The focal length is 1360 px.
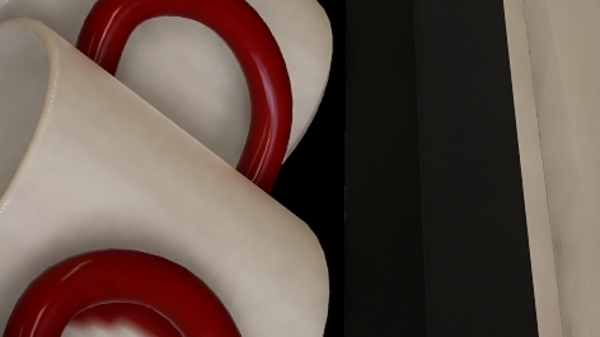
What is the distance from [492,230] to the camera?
1.170 feet

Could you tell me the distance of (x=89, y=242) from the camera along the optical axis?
283 mm

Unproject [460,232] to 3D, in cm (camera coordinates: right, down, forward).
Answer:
(4.0, 1.6, 34.2)

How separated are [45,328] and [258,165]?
0.308ft

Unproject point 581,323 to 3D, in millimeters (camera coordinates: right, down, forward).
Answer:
(234, 129, 1136)

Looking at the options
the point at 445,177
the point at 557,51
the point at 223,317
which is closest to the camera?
the point at 223,317

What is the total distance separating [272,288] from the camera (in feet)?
1.042

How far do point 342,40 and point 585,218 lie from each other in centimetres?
83.6

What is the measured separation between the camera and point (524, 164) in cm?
122.5

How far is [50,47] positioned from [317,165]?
10.1 cm

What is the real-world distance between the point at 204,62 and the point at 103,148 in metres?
0.073

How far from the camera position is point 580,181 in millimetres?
1220

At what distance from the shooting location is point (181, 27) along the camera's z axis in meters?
0.349

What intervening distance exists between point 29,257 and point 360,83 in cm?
12.9

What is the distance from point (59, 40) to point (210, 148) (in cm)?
7.7

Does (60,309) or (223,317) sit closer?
(60,309)

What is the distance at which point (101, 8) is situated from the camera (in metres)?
0.313

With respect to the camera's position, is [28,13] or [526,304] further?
[526,304]

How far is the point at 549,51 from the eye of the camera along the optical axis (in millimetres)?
1337

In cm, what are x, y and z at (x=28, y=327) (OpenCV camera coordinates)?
(-5.2, 3.1, 26.3)

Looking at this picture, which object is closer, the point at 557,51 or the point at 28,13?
the point at 28,13

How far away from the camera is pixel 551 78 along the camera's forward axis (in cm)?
131.6

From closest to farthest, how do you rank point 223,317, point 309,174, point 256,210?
point 223,317
point 256,210
point 309,174
